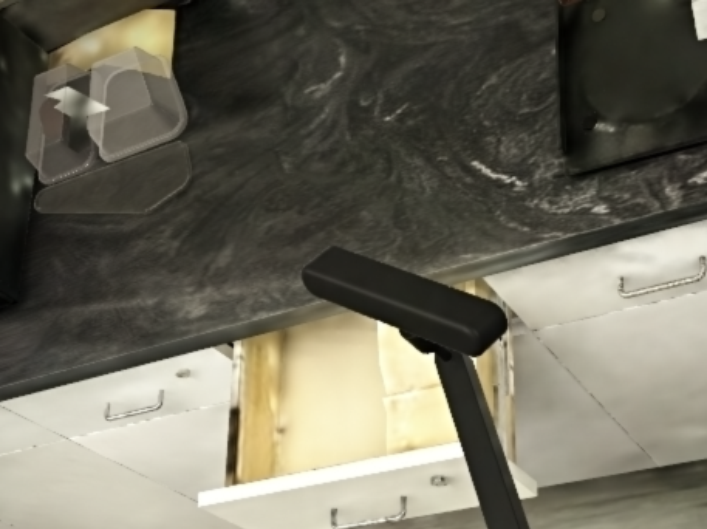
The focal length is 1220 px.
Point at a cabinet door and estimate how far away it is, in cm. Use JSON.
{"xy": [667, 376], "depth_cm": 172.3}
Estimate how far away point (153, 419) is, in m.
1.866
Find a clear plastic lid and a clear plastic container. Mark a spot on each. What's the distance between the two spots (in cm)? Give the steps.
Clear plastic lid: pixel (113, 187), depth ≈ 176.2 cm
Clear plastic container: pixel (61, 132), depth ≈ 177.6 cm
Offset in the image plane ≈ 11.6 cm
Depth offset = 177.6 - 176.2 = 1.4 cm
Total distance = sqrt(offset in the image plane^2 + depth offset^2) = sqrt(11.6^2 + 1.4^2) = 11.7 cm
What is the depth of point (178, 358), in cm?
166.9
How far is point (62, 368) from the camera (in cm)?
168.3
